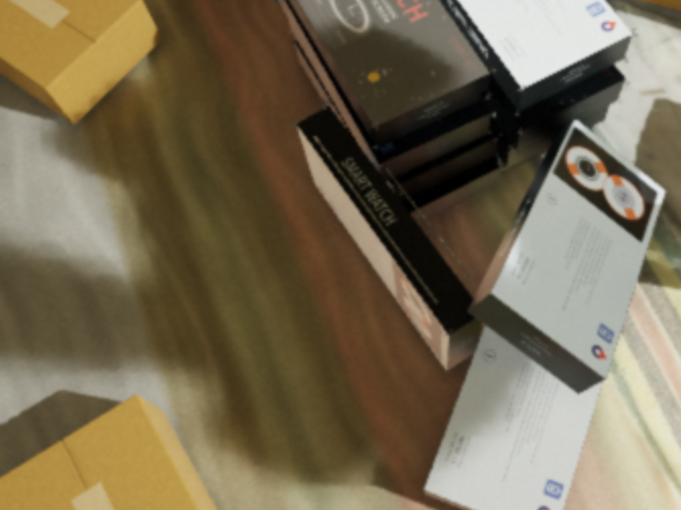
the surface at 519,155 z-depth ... 60.1 cm
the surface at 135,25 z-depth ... 70.0 cm
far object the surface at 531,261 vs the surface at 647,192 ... The surface at 647,192
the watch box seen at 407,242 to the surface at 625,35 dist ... 22.3 cm
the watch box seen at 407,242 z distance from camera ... 52.4 cm
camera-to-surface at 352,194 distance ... 54.4 cm
